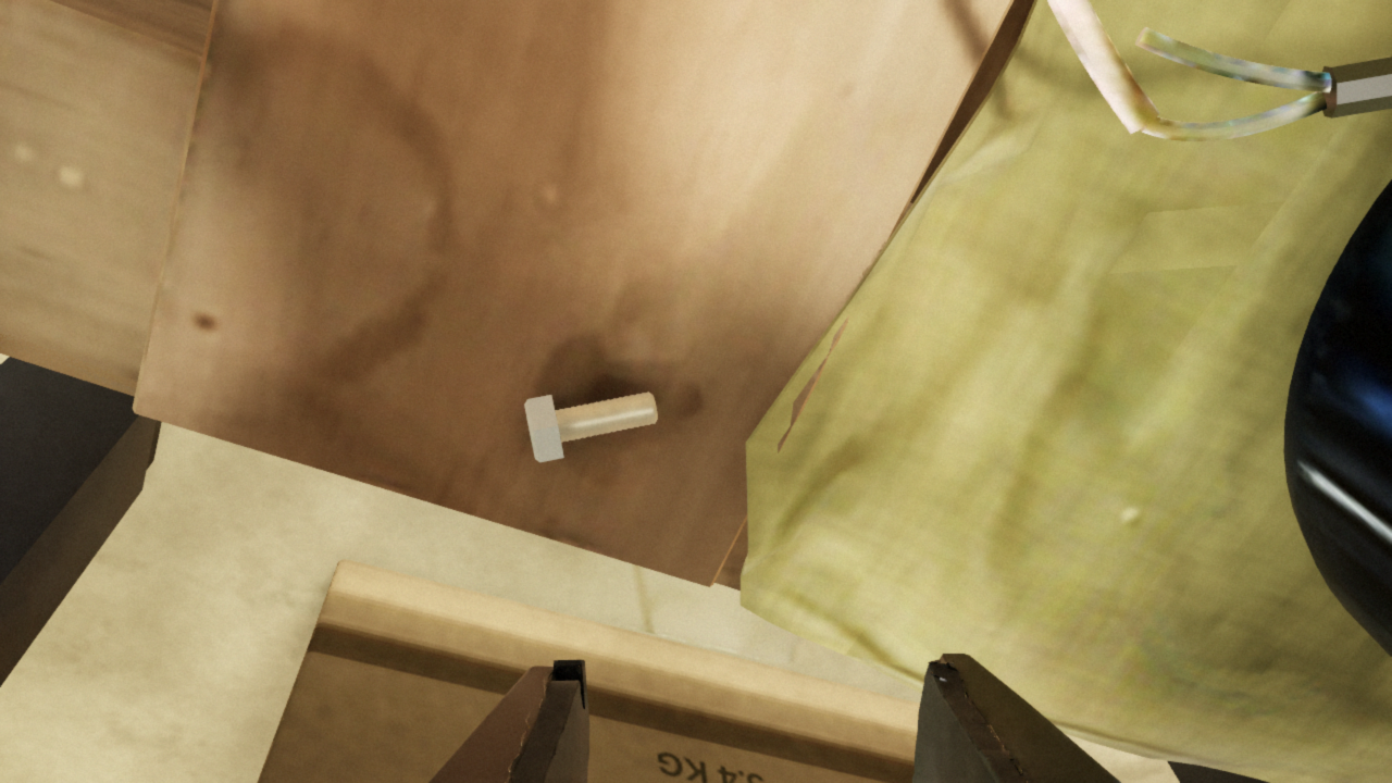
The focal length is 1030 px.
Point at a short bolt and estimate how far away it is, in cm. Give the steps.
Pixel: (545, 422)
Edges: (529, 431), (655, 406)
Apparent size = sqrt((655 - 529)^2 + (431 - 406)^2) = 128 px
True size: about 1.9 cm
Depth = focal length * true size / apparent size = 1030 * 1.9 / 128 = 15.3 cm
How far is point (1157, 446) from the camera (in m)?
0.169
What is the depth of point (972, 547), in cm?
18.1
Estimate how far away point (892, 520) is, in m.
0.181
